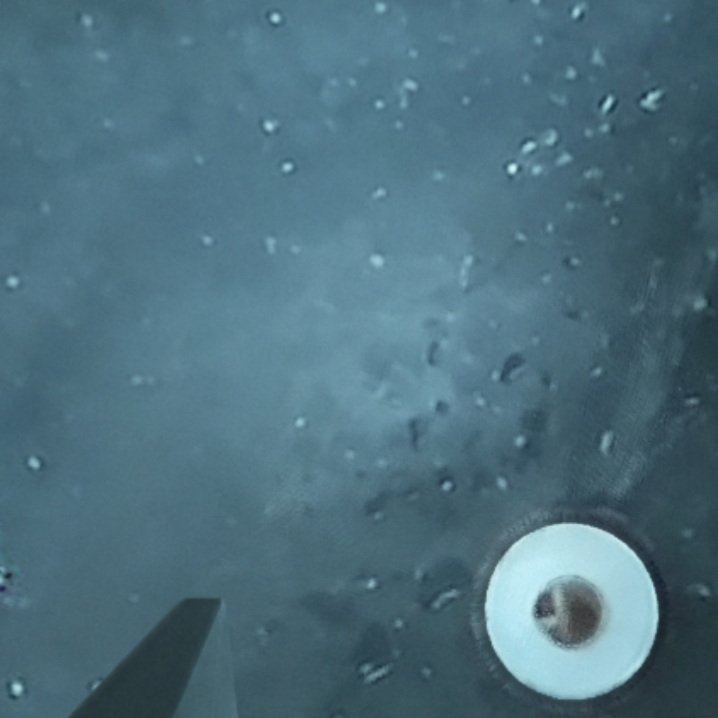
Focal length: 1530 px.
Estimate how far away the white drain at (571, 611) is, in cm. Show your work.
Real size ≈ 6.0 cm
Edges: (571, 524), (571, 699)
Size in the image = 699 − 524 = 175 px
Depth = focal length × real size ÷ size in the image = 1530 × 6.0 ÷ 175 = 52.5 cm
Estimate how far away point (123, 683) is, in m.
0.09
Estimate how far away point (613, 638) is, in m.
0.52
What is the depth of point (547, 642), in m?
0.52
